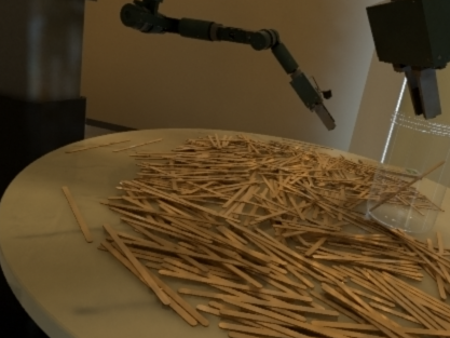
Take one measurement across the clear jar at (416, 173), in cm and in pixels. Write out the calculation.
True size ≈ 9.9 cm
Opposite edges: (378, 163), (448, 182)
Apparent size = √((448 − 378)² + (182 − 163)²) = 73 px
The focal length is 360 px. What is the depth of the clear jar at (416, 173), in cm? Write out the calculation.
Depth = focal length × true size ÷ apparent size = 360 × 9.9 ÷ 73 = 48.8 cm
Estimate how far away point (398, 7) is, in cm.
44.9
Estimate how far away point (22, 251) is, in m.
0.313
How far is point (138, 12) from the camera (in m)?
0.924
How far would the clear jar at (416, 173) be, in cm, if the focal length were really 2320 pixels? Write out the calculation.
Depth = focal length × true size ÷ apparent size = 2320 × 9.9 ÷ 73 = 314.6 cm
